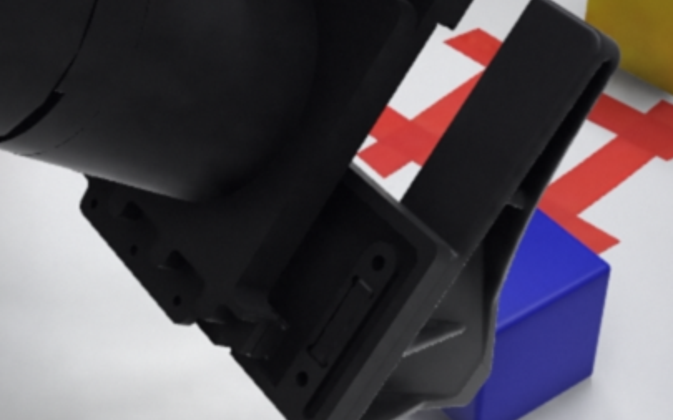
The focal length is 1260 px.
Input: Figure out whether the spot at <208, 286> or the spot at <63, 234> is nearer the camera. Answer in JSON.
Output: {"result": "spot at <208, 286>"}
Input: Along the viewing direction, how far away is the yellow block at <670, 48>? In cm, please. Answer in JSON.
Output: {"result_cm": 50.1}
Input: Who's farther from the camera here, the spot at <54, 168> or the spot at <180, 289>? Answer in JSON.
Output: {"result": "spot at <54, 168>"}
